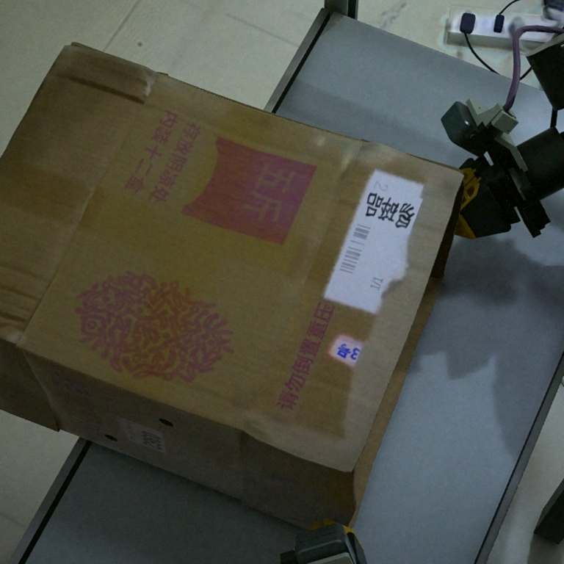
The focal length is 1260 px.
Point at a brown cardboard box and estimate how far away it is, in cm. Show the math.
Pixel: (244, 238)
Endpoints: (133, 457), (264, 110)
Size in pixels = sqrt((264 - 133)^2 + (457 - 110)^2) = 371 px
Real size ≈ 34.2 cm
Distance from the camera = focal length * real size / size in pixels = 1260 * 34.2 / 371 = 116.2 cm
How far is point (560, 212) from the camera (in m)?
1.32
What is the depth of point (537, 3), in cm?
239.4
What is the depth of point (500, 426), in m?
1.23
